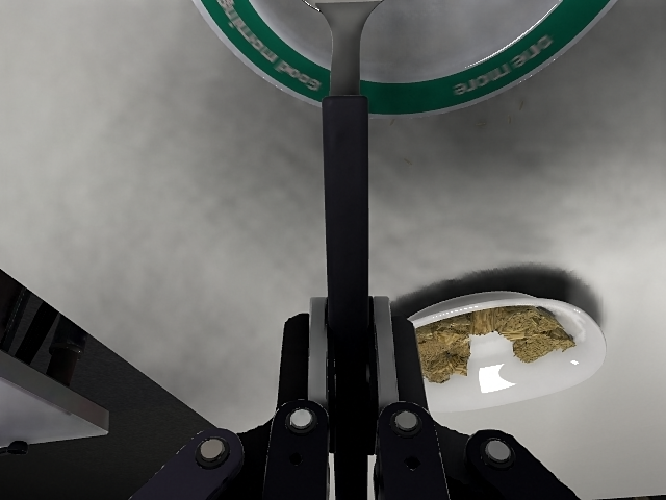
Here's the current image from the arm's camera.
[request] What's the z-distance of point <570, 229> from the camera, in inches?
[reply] 14.7in
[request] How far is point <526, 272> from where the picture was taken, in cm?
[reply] 41.6cm
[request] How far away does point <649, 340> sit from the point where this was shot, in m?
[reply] 0.517m
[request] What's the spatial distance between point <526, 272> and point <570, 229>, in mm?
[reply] 56mm
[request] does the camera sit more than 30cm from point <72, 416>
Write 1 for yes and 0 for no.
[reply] 1
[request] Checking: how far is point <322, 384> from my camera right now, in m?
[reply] 0.120m
